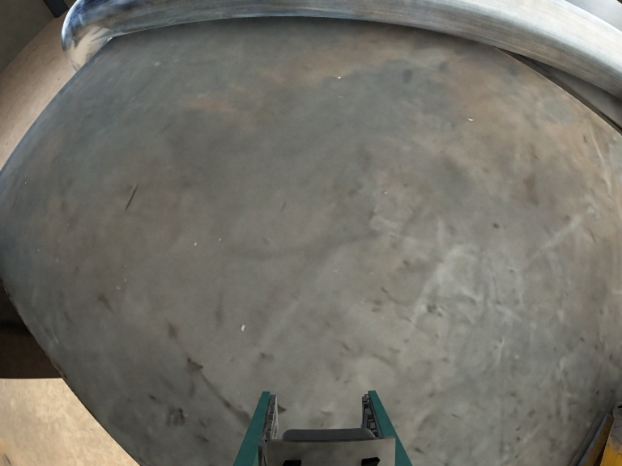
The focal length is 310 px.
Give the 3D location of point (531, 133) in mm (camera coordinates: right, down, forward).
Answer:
(233, -105, 260)

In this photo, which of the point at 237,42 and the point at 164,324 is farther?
the point at 237,42

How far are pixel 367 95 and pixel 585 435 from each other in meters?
0.40

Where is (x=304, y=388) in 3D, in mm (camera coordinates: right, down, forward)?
(-5, 111, 203)

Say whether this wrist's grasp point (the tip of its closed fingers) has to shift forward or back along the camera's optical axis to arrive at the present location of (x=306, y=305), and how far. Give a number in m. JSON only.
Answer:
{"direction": "forward", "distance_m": 0.077}

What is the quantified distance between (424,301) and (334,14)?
326 millimetres

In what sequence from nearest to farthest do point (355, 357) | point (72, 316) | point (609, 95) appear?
point (355, 357), point (72, 316), point (609, 95)

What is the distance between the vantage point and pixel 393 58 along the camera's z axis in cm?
30.2

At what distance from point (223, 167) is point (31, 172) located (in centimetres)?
30.6

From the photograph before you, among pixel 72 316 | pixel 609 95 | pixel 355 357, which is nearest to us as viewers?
pixel 355 357

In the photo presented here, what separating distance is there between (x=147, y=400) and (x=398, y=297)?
0.712 feet

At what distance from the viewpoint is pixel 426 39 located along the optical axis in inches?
12.30

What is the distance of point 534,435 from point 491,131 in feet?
0.93

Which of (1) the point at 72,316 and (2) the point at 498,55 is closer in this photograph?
(1) the point at 72,316

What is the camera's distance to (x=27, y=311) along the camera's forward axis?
23.4 cm

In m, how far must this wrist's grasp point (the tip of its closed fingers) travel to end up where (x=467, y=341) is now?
0.13

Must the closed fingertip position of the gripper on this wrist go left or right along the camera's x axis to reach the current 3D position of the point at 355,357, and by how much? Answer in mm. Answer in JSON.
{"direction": "right", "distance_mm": 27}

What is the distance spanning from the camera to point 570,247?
8.57 inches

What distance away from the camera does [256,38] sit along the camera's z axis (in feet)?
1.09

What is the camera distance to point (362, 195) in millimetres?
249

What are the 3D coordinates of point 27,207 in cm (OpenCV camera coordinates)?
(-35.8, -3.2, 27.8)

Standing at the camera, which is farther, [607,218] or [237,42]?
[237,42]

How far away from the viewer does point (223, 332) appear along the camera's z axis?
0.720 feet

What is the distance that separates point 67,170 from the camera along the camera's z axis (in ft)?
0.95

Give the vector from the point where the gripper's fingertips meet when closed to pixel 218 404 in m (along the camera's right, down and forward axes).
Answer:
(-0.074, 0.034, 0.056)

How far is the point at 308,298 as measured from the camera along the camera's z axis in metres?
0.23

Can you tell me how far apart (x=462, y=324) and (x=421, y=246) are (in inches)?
2.69
